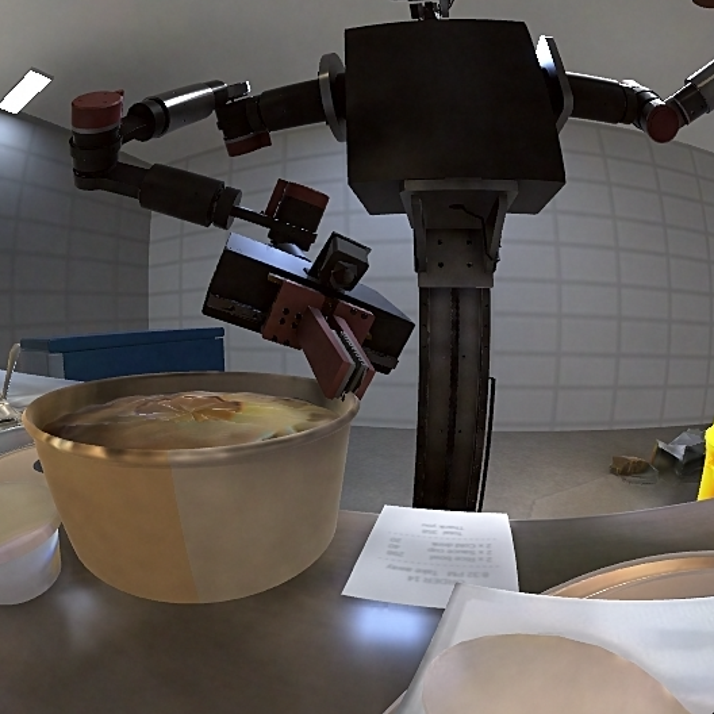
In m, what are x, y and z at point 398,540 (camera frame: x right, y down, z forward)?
(0.023, 0.096, 0.171)

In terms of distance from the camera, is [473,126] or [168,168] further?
[473,126]

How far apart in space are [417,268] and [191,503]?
2.039 ft

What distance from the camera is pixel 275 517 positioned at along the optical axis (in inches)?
3.78

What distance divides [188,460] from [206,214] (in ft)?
1.18

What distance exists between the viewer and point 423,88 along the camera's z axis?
0.39 meters

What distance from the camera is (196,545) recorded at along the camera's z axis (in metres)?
0.08

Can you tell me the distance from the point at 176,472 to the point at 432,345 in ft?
2.17

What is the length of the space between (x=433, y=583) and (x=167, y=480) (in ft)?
0.40

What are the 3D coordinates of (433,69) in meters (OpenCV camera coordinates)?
(0.115, -0.407, 0.385)

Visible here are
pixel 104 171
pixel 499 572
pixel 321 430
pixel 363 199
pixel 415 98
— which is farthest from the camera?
pixel 363 199

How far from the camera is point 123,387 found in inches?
6.77

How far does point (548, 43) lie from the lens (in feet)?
1.11

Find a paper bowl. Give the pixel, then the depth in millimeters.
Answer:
(183, 524), 80 millimeters

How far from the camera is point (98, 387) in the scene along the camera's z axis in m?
0.15

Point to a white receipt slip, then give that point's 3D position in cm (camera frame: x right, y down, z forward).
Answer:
(407,541), at (2.7, 9.7, 16.9)

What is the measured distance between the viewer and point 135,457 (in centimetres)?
7.1

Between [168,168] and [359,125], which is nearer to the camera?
[168,168]

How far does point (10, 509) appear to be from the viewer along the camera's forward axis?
10.0 cm
